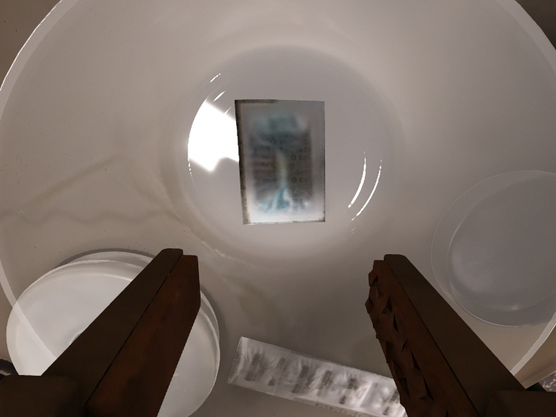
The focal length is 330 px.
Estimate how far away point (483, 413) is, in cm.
3.3
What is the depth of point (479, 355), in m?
0.041
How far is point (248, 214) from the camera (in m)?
0.138
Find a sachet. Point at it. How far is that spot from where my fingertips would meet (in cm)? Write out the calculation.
Where the fingertips would meet: at (282, 282), depth ~ 6.8 cm
Sachet: at (287, 184), depth ~ 13.2 cm
Ahead = object depth - fingertip depth = 13.2 - 6.8 = 6.4 cm
Right of the fingertips ~ 0.3 cm
Down from the fingertips ~ -2.5 cm
Total distance = sqrt(ahead**2 + right**2 + down**2) = sqrt(6.4**2 + 0.3**2 + (-2.5)**2) = 6.9 cm
